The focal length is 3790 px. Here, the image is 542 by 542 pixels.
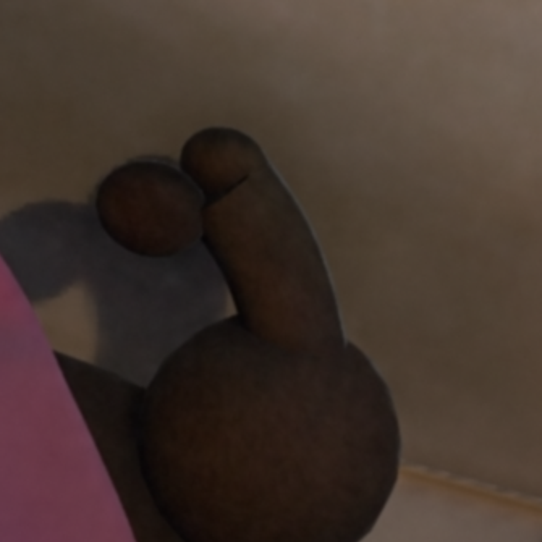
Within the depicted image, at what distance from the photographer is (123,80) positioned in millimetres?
687

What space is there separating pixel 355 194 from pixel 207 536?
72 millimetres

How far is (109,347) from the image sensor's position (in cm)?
75.0

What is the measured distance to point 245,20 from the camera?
2.182ft

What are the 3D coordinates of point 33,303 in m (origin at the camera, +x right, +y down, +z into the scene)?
(-0.047, 0.006, 0.747)

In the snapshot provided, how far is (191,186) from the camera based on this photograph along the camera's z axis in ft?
2.15

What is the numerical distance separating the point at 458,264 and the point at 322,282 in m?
0.04

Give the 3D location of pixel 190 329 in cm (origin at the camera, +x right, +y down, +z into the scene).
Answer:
(-1.6, 1.1, 73.8)

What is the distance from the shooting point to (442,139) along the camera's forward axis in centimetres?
67.3

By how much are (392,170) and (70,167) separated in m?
0.07

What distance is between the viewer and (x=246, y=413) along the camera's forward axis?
654 mm

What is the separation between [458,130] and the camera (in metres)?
0.67

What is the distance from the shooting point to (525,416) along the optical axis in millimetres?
727

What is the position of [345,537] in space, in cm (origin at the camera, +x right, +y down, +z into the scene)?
(1.3, 4.7, 66.6)

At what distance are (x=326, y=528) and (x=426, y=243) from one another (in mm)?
64

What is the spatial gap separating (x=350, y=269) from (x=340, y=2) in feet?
0.23

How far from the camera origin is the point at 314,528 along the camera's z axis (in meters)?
0.66
